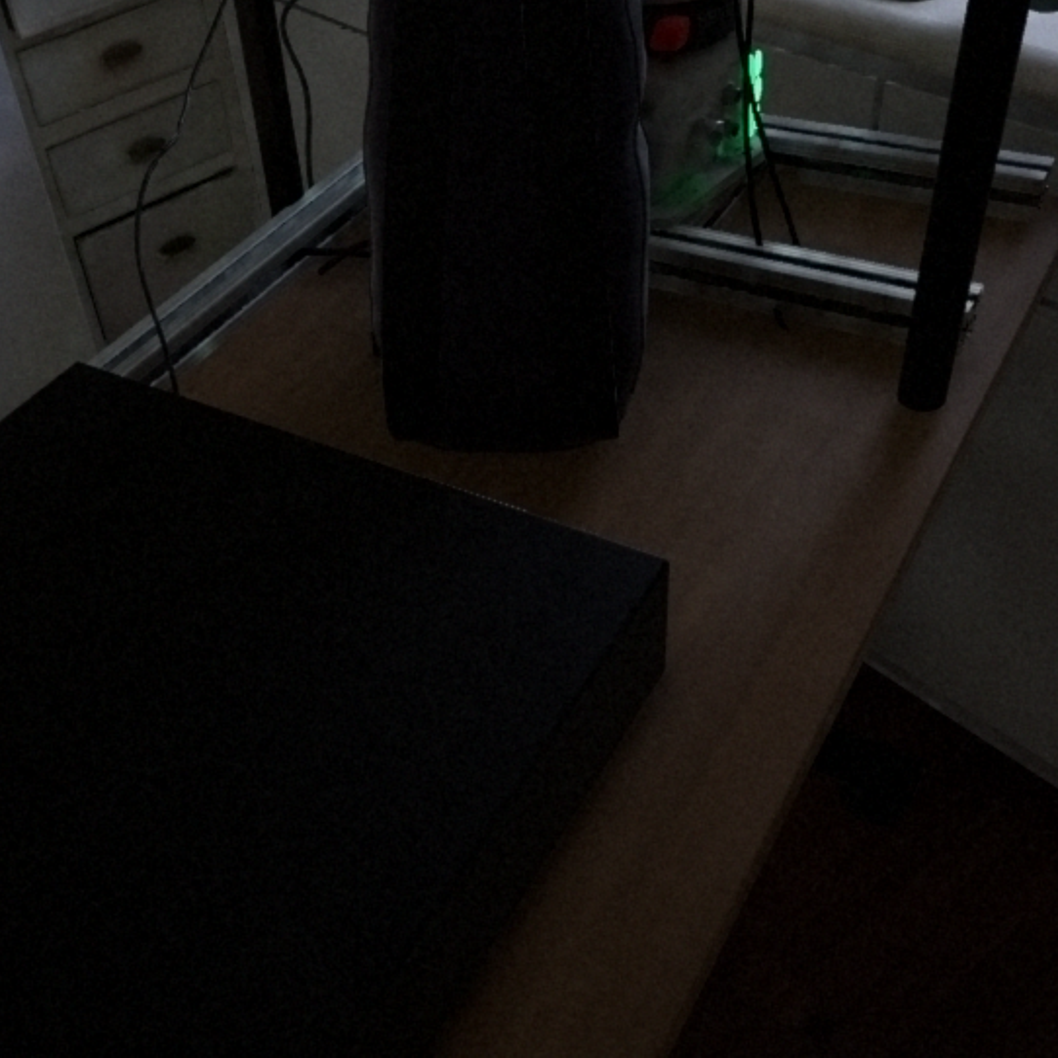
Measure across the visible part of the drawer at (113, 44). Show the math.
Actual size ≈ 12.5 cm
Edges: (103, 17), (130, 89)
Size in the image = sqrt((130 - 103)^2 + (89 - 17)^2) = 77 px
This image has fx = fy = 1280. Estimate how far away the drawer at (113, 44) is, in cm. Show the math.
Distance = focal length * actual size / size in the image = 1280 * 12.5 / 77 = 207.8 cm
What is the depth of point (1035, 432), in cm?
126.5
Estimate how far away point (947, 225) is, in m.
0.784
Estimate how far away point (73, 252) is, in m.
2.261
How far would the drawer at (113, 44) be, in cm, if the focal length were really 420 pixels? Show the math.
Distance = focal length * actual size / size in the image = 420 * 12.5 / 77 = 68.2 cm
